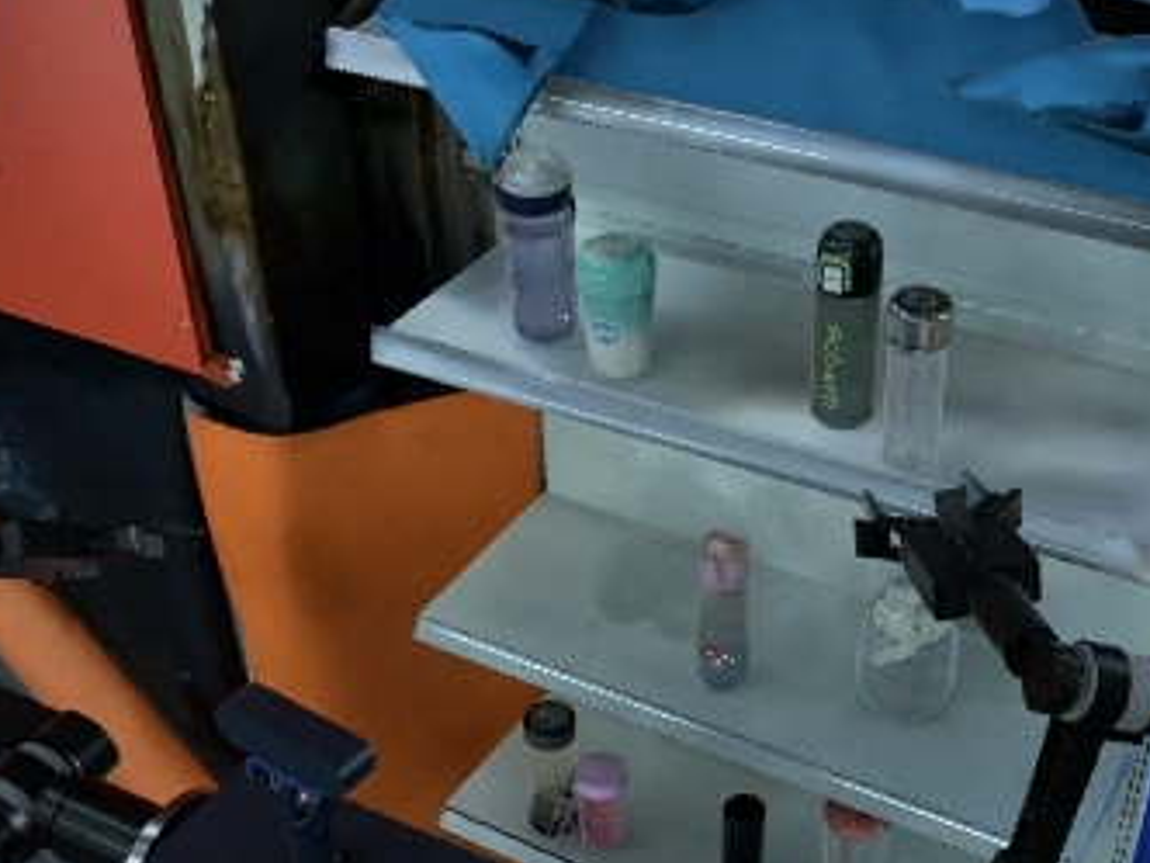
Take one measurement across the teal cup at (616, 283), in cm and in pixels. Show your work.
True size ~ 16.0 cm
Opposite edges: (616, 232), (616, 376)
Size in pixels = 376 - 232 = 144 px
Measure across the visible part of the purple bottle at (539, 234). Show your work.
True size ~ 22.6 cm
Opposite edges: (528, 145), (554, 342)
Size in pixels = sqrt((554 - 528)**2 + (342 - 145)**2) = 199 px
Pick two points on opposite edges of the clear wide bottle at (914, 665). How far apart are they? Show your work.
True size ~ 13.5 cm
Opposite edges: (866, 617), (945, 696)
Size in pixels = sqrt((945 - 866)**2 + (696 - 617)**2) = 112 px
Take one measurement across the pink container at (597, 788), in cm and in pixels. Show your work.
True size ~ 14.2 cm
Opposite edges: (597, 752), (597, 848)
Size in pixels = 848 - 752 = 96 px
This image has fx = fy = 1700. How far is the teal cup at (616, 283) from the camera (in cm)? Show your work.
Distance from the camera = focal length * true size / size in pixels = 1700 * 16.0 / 144 = 188.9 cm
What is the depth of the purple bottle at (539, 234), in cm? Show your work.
Distance from the camera = focal length * true size / size in pixels = 1700 * 22.6 / 199 = 193.1 cm
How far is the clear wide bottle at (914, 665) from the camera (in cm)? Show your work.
Distance from the camera = focal length * true size / size in pixels = 1700 * 13.5 / 112 = 204.9 cm
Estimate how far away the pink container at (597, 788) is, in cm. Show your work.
Distance from the camera = focal length * true size / size in pixels = 1700 * 14.2 / 96 = 251.5 cm
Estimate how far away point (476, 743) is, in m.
2.641
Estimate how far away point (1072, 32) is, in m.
1.492
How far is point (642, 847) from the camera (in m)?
2.413
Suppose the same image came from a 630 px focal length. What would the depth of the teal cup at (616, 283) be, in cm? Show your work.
Distance from the camera = focal length * true size / size in pixels = 630 * 16.0 / 144 = 70.0 cm
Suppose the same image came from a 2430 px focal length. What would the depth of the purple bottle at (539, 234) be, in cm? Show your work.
Distance from the camera = focal length * true size / size in pixels = 2430 * 22.6 / 199 = 276.0 cm
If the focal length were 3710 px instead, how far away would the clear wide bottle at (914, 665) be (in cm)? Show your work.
Distance from the camera = focal length * true size / size in pixels = 3710 * 13.5 / 112 = 447.2 cm
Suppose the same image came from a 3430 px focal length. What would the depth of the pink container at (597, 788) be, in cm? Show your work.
Distance from the camera = focal length * true size / size in pixels = 3430 * 14.2 / 96 = 507.4 cm
